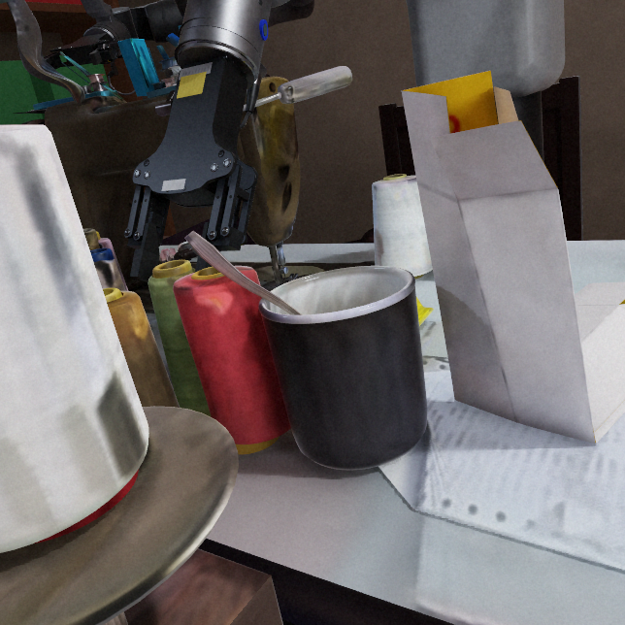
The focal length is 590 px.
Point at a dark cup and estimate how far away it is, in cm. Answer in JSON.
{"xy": [367, 332], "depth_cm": 28.3}
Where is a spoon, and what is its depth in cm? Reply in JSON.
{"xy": [193, 238], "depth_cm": 30.2}
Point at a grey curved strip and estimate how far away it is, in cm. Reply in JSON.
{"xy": [20, 18], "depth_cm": 65.4}
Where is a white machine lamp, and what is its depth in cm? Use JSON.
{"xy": [304, 84], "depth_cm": 56.7}
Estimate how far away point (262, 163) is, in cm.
58.0
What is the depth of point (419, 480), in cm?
30.0
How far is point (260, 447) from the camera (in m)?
0.35
